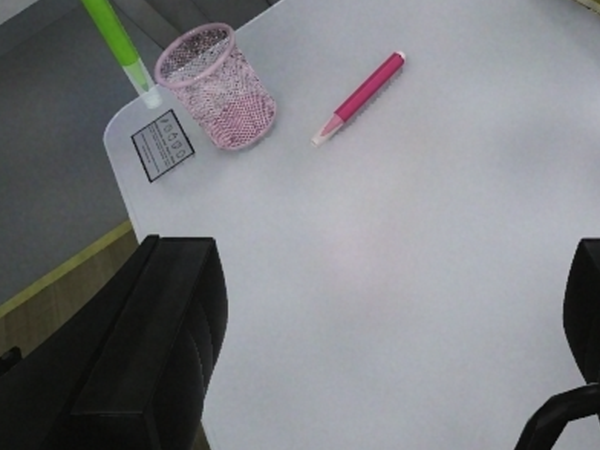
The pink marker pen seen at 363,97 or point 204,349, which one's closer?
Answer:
Point 204,349.
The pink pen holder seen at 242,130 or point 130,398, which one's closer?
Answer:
Point 130,398.
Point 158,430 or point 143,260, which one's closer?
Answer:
Point 158,430.
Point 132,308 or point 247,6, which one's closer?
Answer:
Point 132,308.
